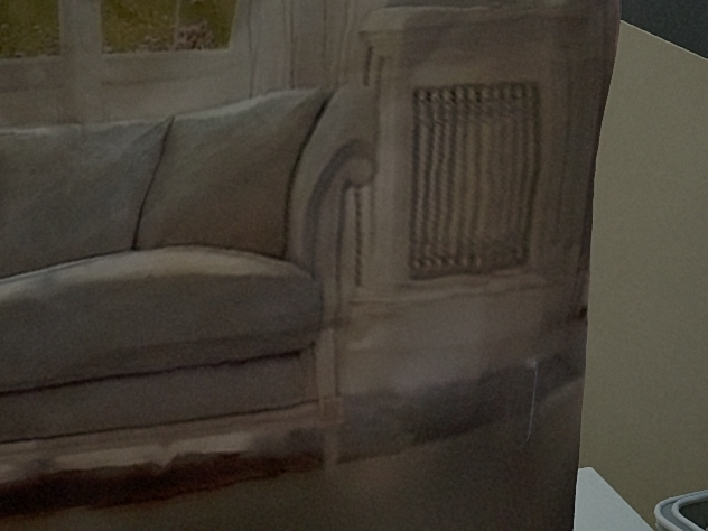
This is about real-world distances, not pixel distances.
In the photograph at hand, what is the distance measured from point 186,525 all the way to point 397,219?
0.364 metres

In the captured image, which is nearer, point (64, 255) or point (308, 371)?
point (64, 255)

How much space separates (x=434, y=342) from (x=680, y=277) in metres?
1.697

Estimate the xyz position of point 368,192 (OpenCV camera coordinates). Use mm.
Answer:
(14, -71, 2753)

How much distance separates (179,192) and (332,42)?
0.678ft

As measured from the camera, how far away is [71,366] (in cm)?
262.7

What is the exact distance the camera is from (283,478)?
2764 mm

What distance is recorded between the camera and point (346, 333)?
9.106 feet

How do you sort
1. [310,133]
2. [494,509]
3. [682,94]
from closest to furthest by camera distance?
[310,133] < [494,509] < [682,94]

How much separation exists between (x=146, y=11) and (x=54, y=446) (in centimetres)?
41.9

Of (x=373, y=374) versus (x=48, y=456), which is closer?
(x=48, y=456)

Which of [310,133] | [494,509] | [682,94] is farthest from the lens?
[682,94]

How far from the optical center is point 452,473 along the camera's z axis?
287.9 centimetres

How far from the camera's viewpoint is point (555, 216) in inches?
112.71

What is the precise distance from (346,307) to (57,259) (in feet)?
1.090

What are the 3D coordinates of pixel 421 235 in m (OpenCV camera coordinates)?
(0.067, -0.029, 2.793)

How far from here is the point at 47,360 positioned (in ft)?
8.569

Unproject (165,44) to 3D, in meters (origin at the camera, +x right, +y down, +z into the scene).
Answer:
(-0.169, -0.198, 2.531)

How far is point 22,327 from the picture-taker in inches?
101.70

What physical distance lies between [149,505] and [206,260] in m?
0.240

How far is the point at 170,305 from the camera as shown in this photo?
8.762 feet

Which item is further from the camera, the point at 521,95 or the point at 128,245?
the point at 521,95

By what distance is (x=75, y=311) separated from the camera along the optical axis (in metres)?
2.618
